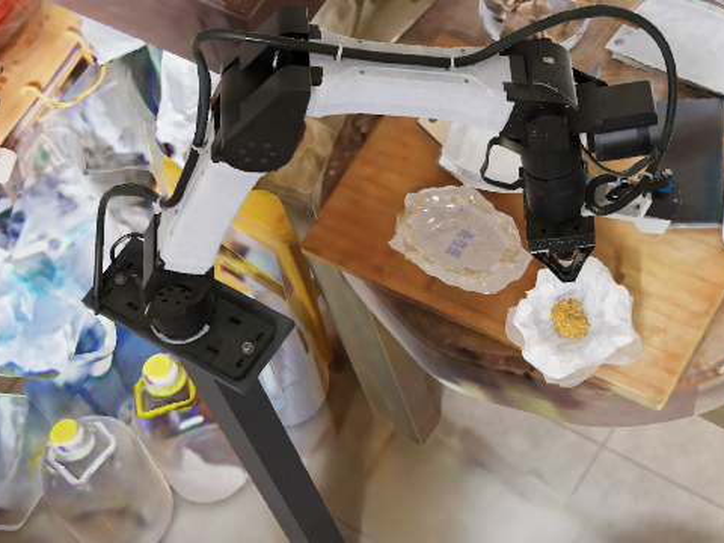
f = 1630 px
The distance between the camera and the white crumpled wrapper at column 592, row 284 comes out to 1.63 metres.
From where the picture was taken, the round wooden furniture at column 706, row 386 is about 1.64 metres away.
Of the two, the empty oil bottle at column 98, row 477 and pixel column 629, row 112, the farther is the empty oil bottle at column 98, row 477.
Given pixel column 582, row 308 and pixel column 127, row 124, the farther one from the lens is pixel column 127, row 124.
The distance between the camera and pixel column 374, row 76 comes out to 1.37 metres.
